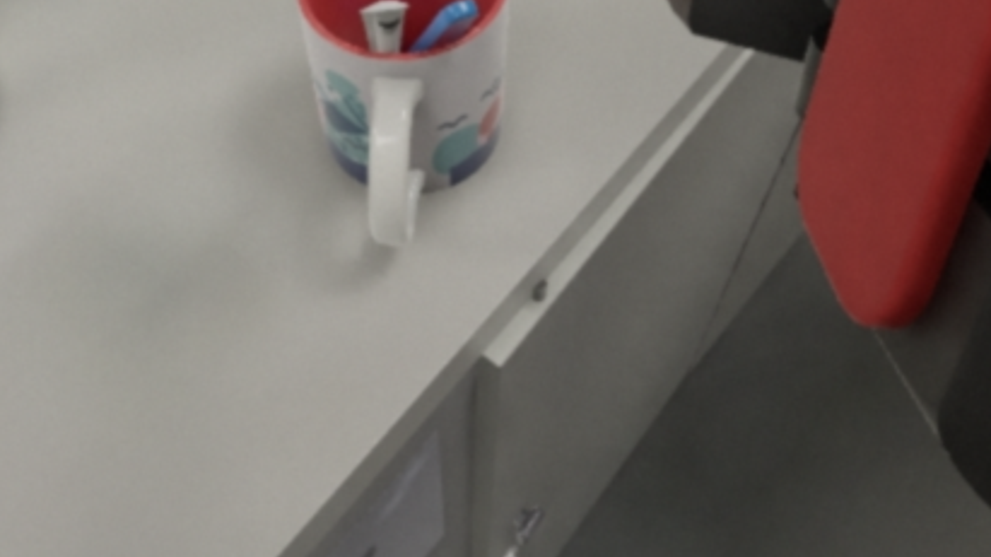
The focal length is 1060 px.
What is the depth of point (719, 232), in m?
0.79
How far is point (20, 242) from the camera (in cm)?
45.9
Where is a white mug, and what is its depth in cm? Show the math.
Position in the image: (435, 145)
Endpoints: (315, 89), (505, 53)
Size in the image = sqrt((505 - 315)**2 + (89 - 53)**2) = 193 px
Real size ~ 7.6 cm
Depth = focal length * real size / size in the image = 1060 * 7.6 / 193 = 41.7 cm
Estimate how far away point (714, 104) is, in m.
0.51
